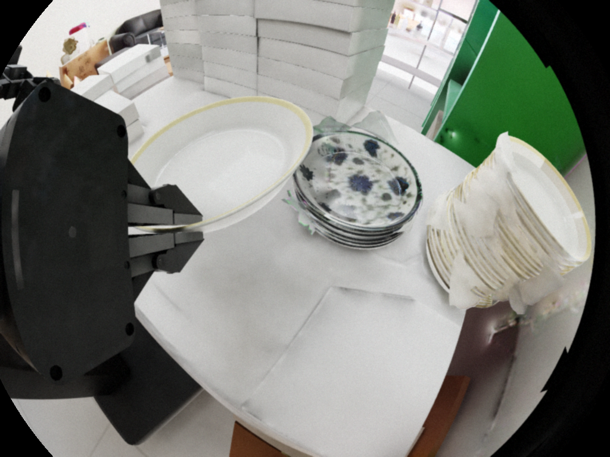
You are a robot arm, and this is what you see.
1. Which one is closer up, the spot at pixel x=214, y=268 or the spot at pixel x=484, y=210?
A: the spot at pixel x=214, y=268
B: the spot at pixel x=484, y=210
B
2. What's the distance from my viewpoint to the gold rimmed plate at x=563, y=219?
A: 9.9 centimeters
B: 18.8 centimeters
B
3. need distance the gold rimmed plate at x=563, y=219 to the blue patterned plate at x=334, y=160
A: 37.4 centimeters
B: 52.8 centimeters
C: 26.5 centimeters
D: 74.4 centimeters
A
4. The spot at pixel x=256, y=191 and the blue patterned plate at x=334, y=160: which is further from the camera?
A: the spot at pixel x=256, y=191
B: the blue patterned plate at x=334, y=160
B
5. How much distance separates the camera from the spot at pixel x=360, y=23?
A: 49.5 centimeters
B: 26.3 centimeters
C: 93.0 centimeters
D: 14.0 centimeters
B
6. What depth does the camera see the spot at pixel x=166, y=353 at?
A: 162.0 centimeters
B: 65.1 centimeters
C: 102.7 centimeters
D: 255.4 centimeters
B
7. Compute the depth of the spot at pixel x=416, y=308 in camera coordinates.
A: 46.9 centimeters
B: 11.2 centimeters
C: 29.1 centimeters
D: 18.1 centimeters
C
8. How far from the camera would you say the spot at pixel x=255, y=417 is?
A: 20.7 centimeters
B: 11.5 centimeters
C: 37.2 centimeters
A
